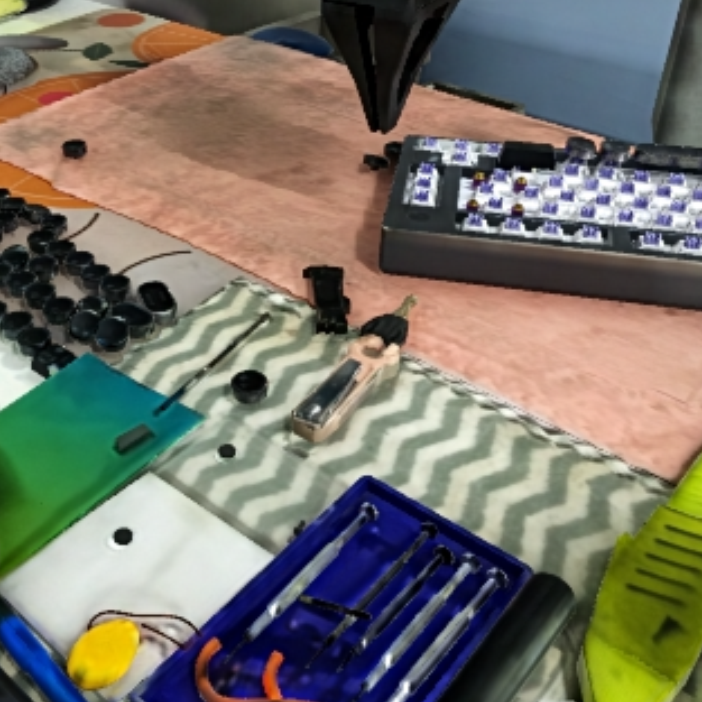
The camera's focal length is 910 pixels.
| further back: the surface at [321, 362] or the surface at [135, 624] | the surface at [321, 362] |
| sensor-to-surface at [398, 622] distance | 12.4 inches |
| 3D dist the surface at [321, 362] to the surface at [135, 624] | 6.5 inches |
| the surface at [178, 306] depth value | 18.2 inches |
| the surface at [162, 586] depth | 12.4 inches |
